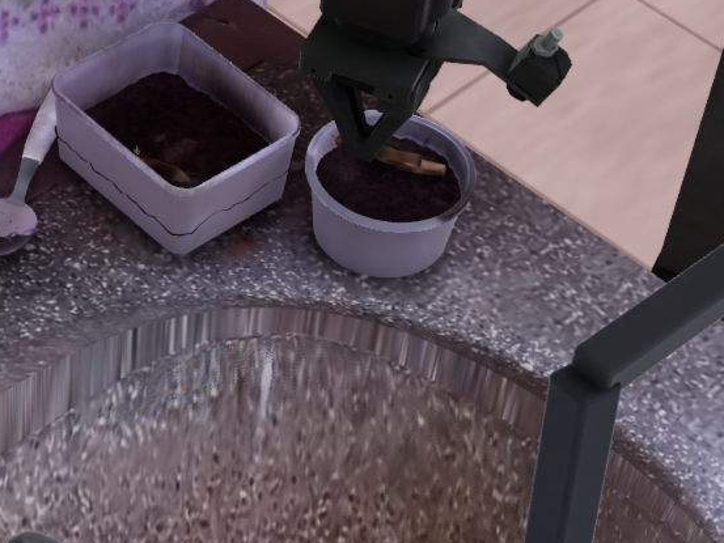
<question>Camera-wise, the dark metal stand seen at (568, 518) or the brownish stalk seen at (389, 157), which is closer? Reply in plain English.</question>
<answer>The dark metal stand is the nearer one.</answer>
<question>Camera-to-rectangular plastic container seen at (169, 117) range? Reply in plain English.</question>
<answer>It's about 1.35 m away.</answer>
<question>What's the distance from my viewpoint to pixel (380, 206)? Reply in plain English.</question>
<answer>Approximately 1.30 m.</answer>
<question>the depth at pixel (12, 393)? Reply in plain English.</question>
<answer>Approximately 1.23 m.</answer>
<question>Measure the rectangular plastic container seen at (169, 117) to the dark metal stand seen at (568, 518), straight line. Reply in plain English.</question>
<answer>Around 0.76 m, point to point.</answer>
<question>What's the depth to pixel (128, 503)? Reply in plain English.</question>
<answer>The depth is 1.31 m.</answer>
